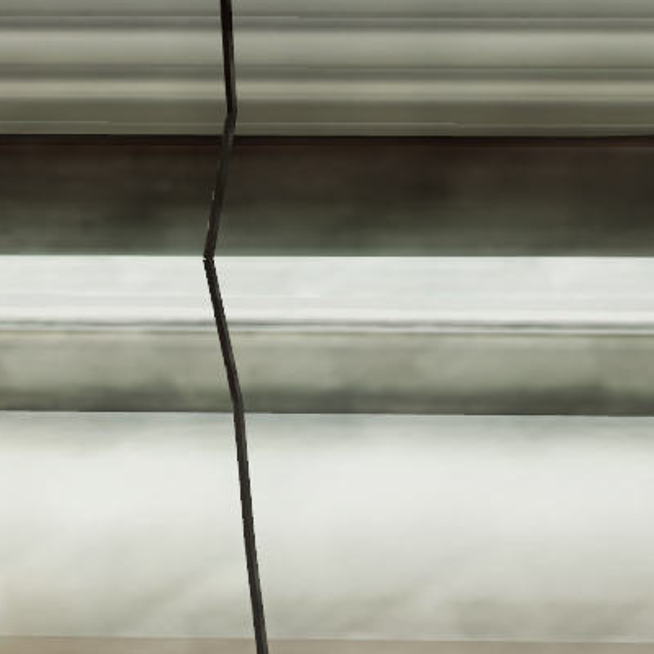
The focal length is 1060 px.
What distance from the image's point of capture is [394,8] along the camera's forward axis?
154 mm

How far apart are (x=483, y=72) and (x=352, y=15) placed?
0.079 feet

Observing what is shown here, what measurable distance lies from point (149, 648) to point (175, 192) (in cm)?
7.0

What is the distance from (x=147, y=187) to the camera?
165mm

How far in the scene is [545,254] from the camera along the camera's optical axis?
0.542 ft

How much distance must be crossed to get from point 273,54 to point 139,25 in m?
0.02

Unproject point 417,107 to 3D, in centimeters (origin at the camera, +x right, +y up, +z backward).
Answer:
(1.4, 3.4, -16.5)

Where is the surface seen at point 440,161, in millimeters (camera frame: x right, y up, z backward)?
(17, 25, -159)

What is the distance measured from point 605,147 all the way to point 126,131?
0.237 ft

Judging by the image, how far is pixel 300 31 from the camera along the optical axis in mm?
166

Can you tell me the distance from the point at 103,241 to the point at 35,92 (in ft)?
0.08

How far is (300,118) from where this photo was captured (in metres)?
0.16

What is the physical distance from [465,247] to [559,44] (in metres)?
0.03

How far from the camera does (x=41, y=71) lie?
6.71 inches

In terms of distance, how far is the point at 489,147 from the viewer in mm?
158

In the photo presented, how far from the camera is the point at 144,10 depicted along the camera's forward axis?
157mm

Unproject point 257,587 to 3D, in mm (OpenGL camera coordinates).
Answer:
(-8, -28, -114)

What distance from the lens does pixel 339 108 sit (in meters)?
0.17
